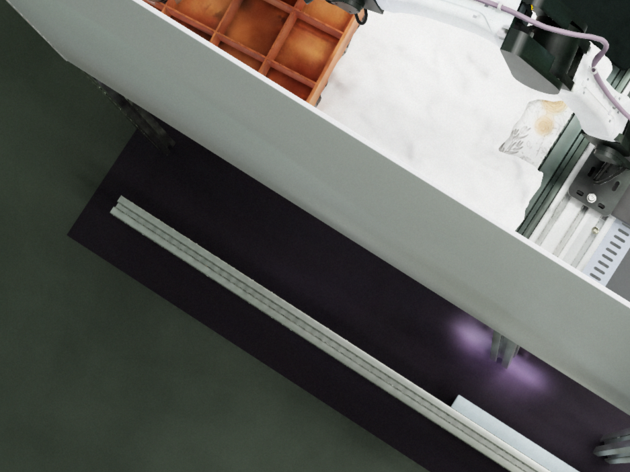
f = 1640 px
[request] Say which is more distant from the camera: the surface at 146,295 or the surface at 566,185.
[reply] the surface at 146,295
[request] Say which is more distant from the camera: the surface at 147,292 or the surface at 621,41.
[reply] the surface at 147,292
[request] Say which is more distant from the camera: the surface at 289,131 or the surface at 181,345.
[reply] the surface at 181,345
